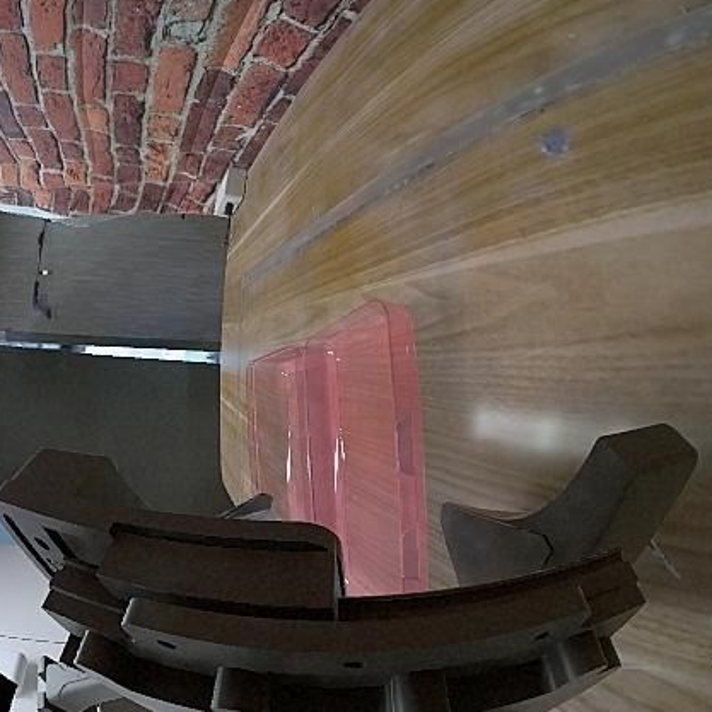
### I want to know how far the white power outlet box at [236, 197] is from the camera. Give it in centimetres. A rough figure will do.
~71 centimetres

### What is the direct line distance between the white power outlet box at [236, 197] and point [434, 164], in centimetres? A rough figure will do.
~63 centimetres

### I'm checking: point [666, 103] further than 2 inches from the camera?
yes

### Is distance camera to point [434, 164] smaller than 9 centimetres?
no

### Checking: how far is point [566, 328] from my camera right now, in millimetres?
~137 millimetres

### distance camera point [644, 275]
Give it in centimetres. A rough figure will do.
~10 centimetres

